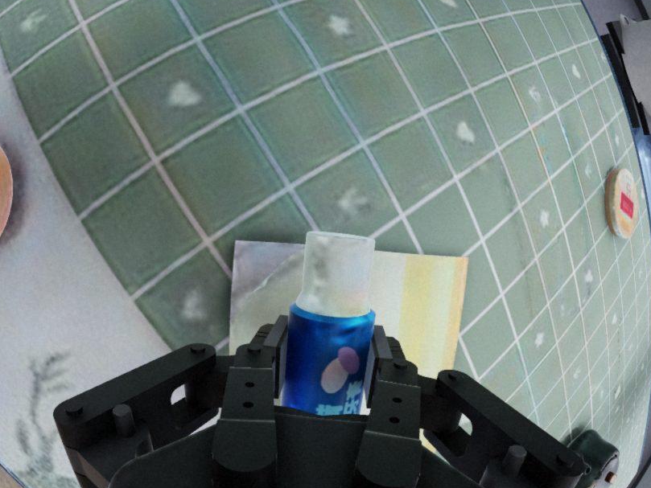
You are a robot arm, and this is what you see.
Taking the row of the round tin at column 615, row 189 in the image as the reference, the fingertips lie below it.
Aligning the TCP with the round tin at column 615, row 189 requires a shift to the right.
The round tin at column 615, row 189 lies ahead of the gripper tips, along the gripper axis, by 6.0 inches.
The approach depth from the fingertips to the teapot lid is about 3.5 inches.
